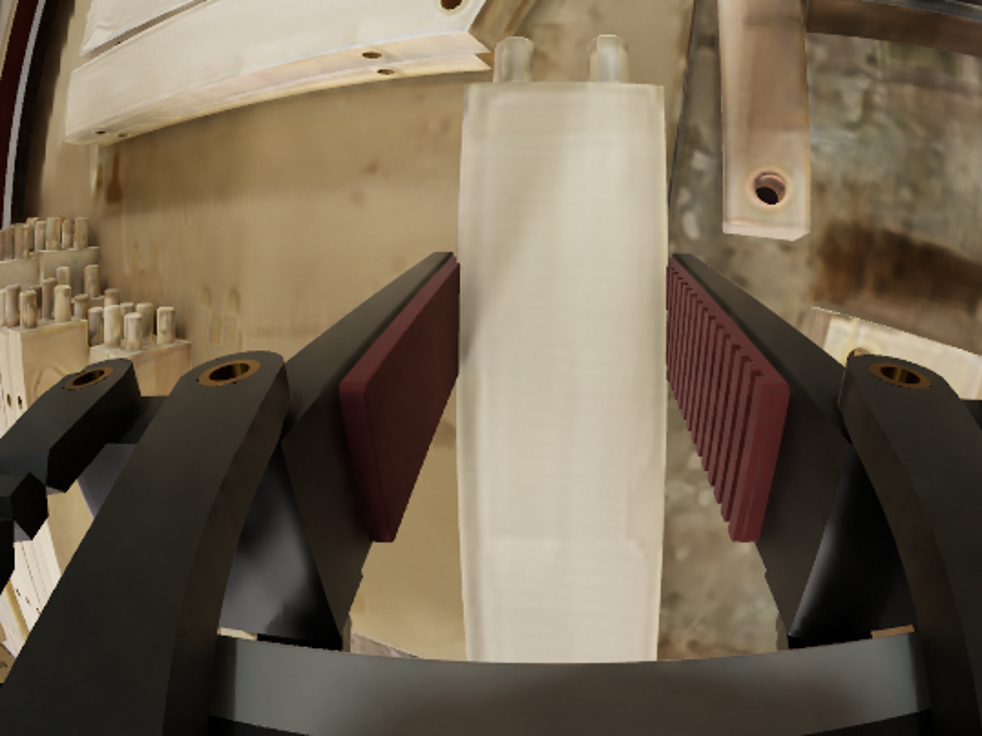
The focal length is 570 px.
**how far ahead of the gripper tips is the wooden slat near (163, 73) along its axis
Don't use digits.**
One hundred eleven millimetres.

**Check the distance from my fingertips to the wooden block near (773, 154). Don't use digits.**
Eighty-one millimetres.

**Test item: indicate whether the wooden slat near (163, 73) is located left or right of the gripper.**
Left.

